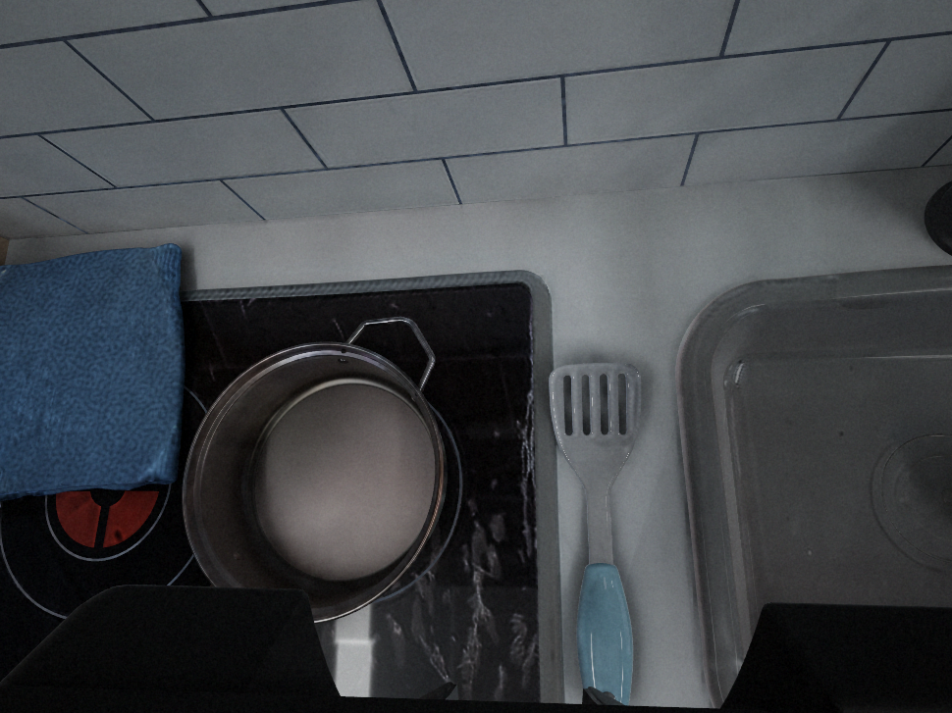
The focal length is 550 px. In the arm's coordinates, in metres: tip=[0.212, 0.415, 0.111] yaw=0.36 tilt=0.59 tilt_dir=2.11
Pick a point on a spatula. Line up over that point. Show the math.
Spatula: pixel (601, 661)
Going straight down, the gripper lands at: (538, 642)
Error right in the image: about 0.022 m
Error up in the image: about -0.003 m
Image right, in the arm's axes = (cos(yaw), sin(yaw)) = (cos(0.36), sin(0.36)) = (0.936, 0.352)
Image up, in the arm's axes = (-sin(yaw), cos(yaw)) = (-0.352, 0.936)
Move = error right * image right + error up * image up = 0.022 * (0.936, 0.352) + (-0.003) * (-0.352, 0.936) = (0.022, 0.005) m
New position = tip + move = (0.212, 0.415) + (0.022, 0.005) = (0.234, 0.420) m
Length of the move = sqrt(0.022^2 + 0.005^2) = 0.023 m
Lined up to begin with (within 0.02 m)? 0.023 >= 0.02, so no
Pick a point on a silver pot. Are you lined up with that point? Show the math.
Silver pot: pixel (326, 519)
Going straight down, the gripper lands at: (538, 642)
Error right in the image: about -0.086 m
Error up in the image: about 0.041 m
Image right, in the arm's axes = (cos(yaw), sin(yaw)) = (cos(0.36), sin(0.36)) = (0.936, 0.352)
Image up, in the arm's axes = (-sin(yaw), cos(yaw)) = (-0.352, 0.936)
Move = error right * image right + error up * image up = -0.086 * (0.936, 0.352) + 0.041 * (-0.352, 0.936) = (-0.095, 0.008) m
New position = tip + move = (0.212, 0.415) + (-0.095, 0.008) = (0.117, 0.423) m
Length of the move = sqrt((-0.095)^2 + 0.008^2) = 0.095 m
Lined up (within 0.02 m)? 0.095 >= 0.02, so no
